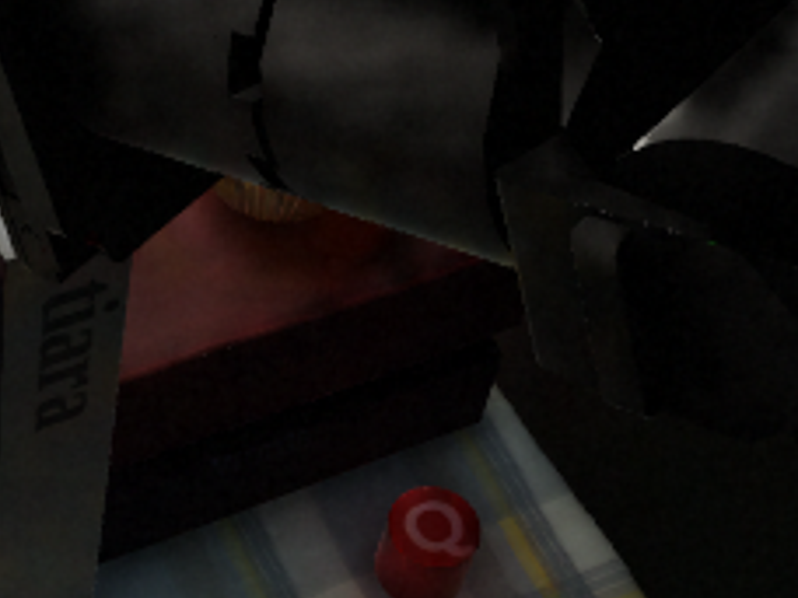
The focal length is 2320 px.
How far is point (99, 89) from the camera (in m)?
0.416
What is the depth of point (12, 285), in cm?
56.1
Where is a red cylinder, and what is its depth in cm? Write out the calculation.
Location: (425, 564)
Edges: (381, 532), (472, 562)
Size in pixels = sqrt((472 - 381)^2 + (562 - 532)^2) = 96 px
Real size ≈ 3.0 cm
Distance from the camera = focal length * real size / size in pixels = 2320 * 3.0 / 96 = 72.5 cm
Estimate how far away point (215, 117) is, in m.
0.394
